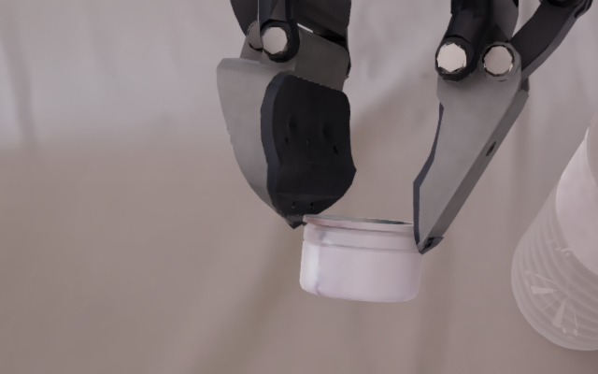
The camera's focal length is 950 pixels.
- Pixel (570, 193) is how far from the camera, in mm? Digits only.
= 370
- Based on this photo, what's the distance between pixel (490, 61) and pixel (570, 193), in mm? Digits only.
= 156
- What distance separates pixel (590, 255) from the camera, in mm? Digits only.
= 372
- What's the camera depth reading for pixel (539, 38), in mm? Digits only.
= 232
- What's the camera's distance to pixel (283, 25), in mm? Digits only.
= 238
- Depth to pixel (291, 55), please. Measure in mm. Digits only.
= 239
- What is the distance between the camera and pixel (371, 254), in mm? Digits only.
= 236
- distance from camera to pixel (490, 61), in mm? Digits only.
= 230
